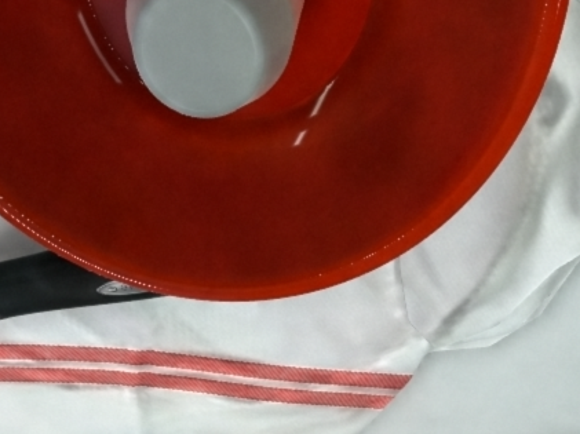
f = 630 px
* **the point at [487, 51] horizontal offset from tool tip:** 2 inches right
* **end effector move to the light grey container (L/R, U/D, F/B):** 1 inch left, 2 inches up, 3 inches forward
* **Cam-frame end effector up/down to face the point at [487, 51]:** Up
